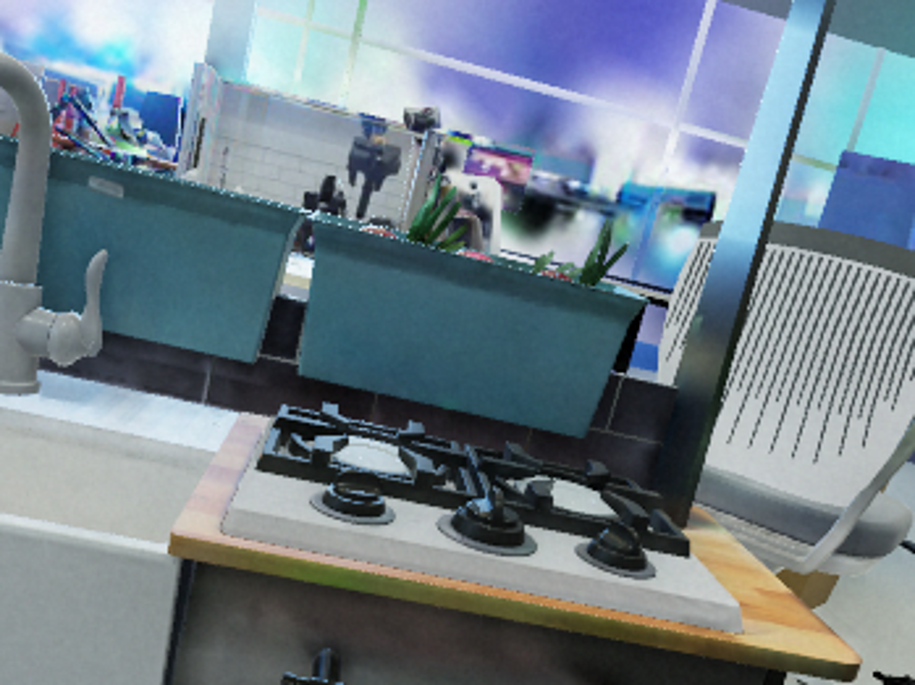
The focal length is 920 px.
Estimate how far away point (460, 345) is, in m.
0.706
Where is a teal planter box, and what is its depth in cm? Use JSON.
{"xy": [559, 339], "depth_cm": 70.8}
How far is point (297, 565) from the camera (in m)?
0.478
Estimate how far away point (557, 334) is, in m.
0.707
